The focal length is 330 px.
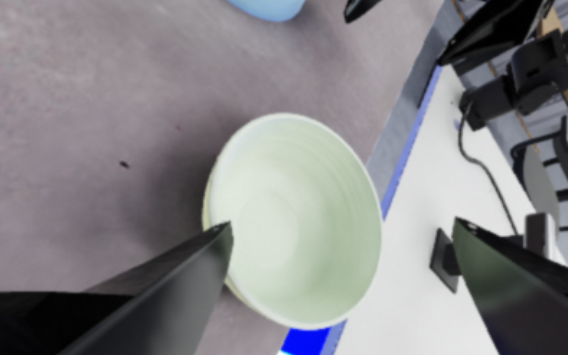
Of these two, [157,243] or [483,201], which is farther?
[483,201]

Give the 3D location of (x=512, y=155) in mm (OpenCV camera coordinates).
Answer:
(1236, -118, 1618)

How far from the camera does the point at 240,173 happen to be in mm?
235

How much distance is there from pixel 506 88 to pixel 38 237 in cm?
57.9

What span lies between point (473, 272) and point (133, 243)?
0.176 metres

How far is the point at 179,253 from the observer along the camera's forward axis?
10.8 centimetres

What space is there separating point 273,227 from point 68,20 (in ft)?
0.573

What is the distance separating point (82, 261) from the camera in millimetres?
184

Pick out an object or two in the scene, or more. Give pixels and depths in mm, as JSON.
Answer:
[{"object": "green bowl", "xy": [322, 273], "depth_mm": 243}]

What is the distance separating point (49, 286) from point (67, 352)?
5.03 inches

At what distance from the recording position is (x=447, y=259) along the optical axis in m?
0.365

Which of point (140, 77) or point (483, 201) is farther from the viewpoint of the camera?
point (483, 201)

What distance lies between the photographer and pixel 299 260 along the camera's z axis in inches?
9.79

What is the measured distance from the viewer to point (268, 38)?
12.24 inches

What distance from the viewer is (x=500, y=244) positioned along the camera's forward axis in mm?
95

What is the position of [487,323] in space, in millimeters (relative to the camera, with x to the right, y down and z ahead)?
(68, 49, 98)

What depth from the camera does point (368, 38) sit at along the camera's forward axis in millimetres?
414
